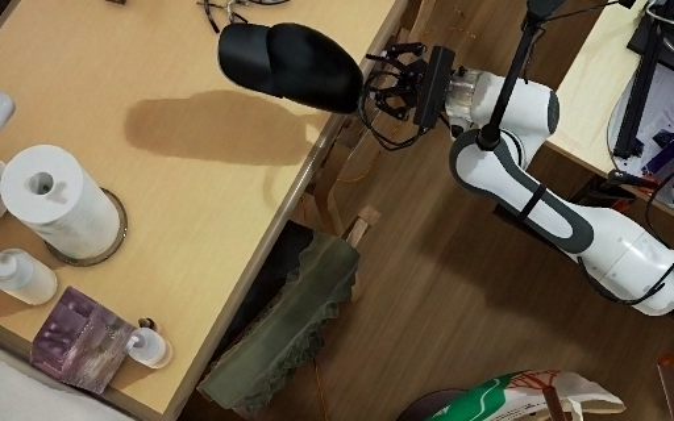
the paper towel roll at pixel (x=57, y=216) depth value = 4.9 feet.
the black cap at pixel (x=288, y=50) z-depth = 5.0 feet.
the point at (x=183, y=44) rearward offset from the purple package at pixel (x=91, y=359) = 1.2 feet.
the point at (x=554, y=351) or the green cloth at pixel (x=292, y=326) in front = The green cloth at pixel (x=292, y=326).
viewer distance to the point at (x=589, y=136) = 5.8 feet.
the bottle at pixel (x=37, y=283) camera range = 5.4 feet.
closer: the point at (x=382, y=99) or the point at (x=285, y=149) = The point at (x=382, y=99).
